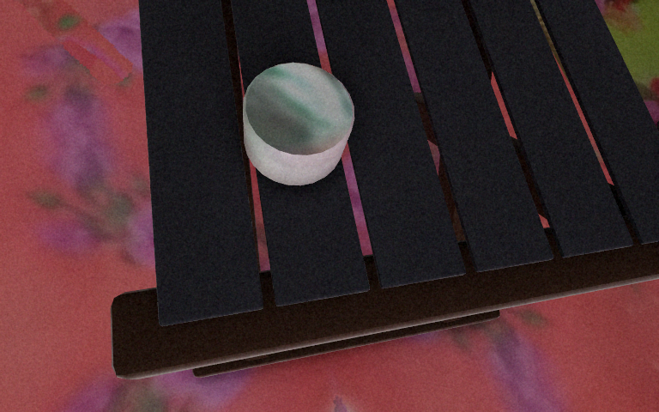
Prompt: Depth estimate for the short white cylinder seen at (285, 112), please. Use a full sentence.
Response: Along the camera's viewing axis, the short white cylinder seen at (285, 112) is 159 millimeters out.

Prompt: distance the short white cylinder seen at (285, 112) and the spot at pixel (146, 231)
Use a full sentence.
Response: The distance of the short white cylinder seen at (285, 112) from the spot at pixel (146, 231) is about 291 millimeters.

Prompt: What's the distance from my viewpoint to the spot at pixel (145, 67)? Use a full sentence.
Response: The spot at pixel (145, 67) sits 187 millimeters from the camera.

Prompt: The spot at pixel (157, 144) to the spot at pixel (349, 189), how far? Use a full sentence.
Response: The straight-line distance between the spot at pixel (157, 144) and the spot at pixel (349, 189) is 288 millimeters.

Prompt: Is the spot at pixel (504, 209) less than 400 millimeters from the camera? True or false?
Response: True

Prompt: Along the viewing direction, how far away is the spot at pixel (157, 144)? Use a full sentence.
Response: The z-distance from the camera to the spot at pixel (157, 144) is 176 millimeters.

